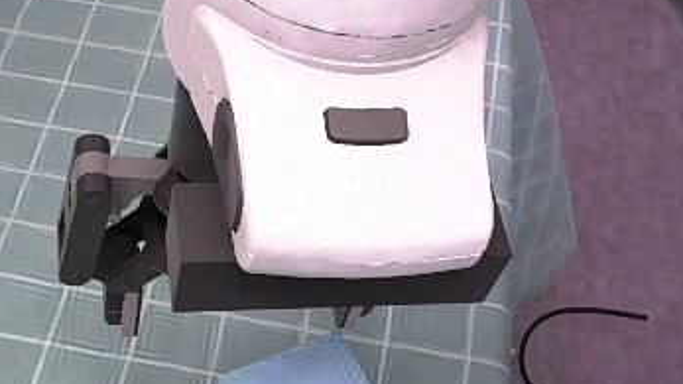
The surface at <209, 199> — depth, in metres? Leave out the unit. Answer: 0.279
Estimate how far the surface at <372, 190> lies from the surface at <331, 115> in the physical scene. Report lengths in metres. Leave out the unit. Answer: 0.021
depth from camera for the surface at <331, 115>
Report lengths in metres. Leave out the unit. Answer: 0.262
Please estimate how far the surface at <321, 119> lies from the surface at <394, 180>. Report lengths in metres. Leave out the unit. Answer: 0.023
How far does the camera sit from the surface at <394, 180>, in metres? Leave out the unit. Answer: 0.262
